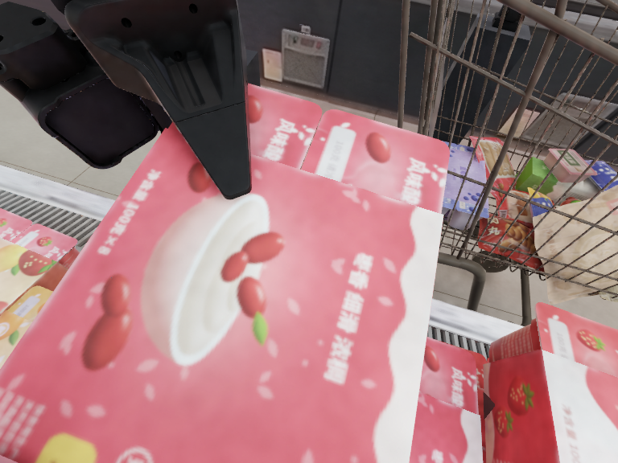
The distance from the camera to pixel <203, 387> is 7.5 cm.
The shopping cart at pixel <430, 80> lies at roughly 31.1 cm from the camera.
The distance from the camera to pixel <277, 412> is 7.4 cm.
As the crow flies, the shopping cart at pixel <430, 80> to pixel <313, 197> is 31.5 cm.
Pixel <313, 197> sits 10.0 cm from the camera.
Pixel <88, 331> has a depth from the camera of 7.9 cm.
